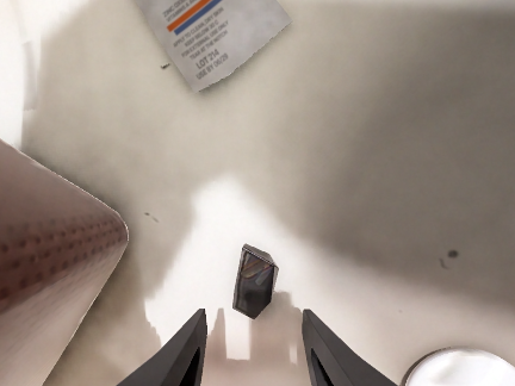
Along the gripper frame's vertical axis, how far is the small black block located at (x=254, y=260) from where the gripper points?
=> Around 1.2cm up, I think.
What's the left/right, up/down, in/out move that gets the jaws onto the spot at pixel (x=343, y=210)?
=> 5.1cm to the right, 4.0cm up and 4.0cm forward in the gripper frame.
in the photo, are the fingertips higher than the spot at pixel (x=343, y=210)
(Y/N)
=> N.
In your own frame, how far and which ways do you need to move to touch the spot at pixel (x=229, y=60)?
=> That's 1.5cm to the left, 11.8cm up and 6.0cm forward.
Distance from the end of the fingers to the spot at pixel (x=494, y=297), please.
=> 13.2cm, roughly.
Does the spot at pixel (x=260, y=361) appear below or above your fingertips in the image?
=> The spot at pixel (x=260, y=361) appears below the fingertips in the image.
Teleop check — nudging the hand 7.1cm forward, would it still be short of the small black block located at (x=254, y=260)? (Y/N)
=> N
